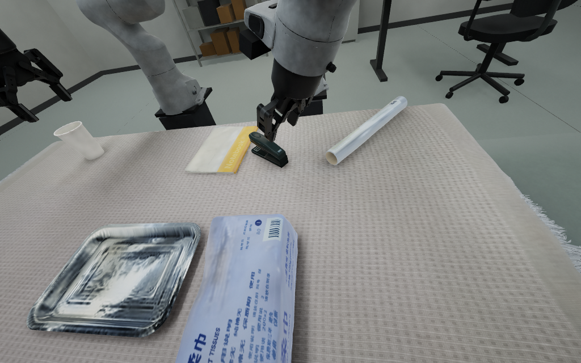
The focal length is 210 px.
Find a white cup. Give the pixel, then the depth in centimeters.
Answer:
(78, 137), 63.3 centimeters

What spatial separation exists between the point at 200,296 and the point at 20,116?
53.9 cm

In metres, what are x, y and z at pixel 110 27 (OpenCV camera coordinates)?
(-0.537, -0.460, 0.630)

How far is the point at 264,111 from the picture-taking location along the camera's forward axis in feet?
1.062

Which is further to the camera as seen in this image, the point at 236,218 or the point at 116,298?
the point at 116,298

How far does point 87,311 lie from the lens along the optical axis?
1.140 ft

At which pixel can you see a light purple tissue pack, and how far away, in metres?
(234, 302), 0.239 metres

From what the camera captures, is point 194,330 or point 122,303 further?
point 122,303

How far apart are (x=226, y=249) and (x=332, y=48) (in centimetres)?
28.9

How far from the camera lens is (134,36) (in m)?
0.663

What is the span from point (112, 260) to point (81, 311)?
0.279ft

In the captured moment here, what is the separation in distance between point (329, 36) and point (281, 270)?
28.1cm

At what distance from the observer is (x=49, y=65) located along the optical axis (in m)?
0.464

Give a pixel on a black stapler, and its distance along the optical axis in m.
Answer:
(276,155), 0.497 m

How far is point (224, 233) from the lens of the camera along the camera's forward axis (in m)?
0.306

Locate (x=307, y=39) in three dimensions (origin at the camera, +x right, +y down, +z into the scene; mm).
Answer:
(19, -157, 234)

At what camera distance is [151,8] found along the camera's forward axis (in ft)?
1.957

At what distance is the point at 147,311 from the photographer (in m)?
0.333

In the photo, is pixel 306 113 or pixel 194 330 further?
pixel 306 113

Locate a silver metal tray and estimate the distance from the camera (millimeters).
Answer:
(96, 279), 386 millimeters

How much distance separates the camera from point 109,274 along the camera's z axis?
0.388m
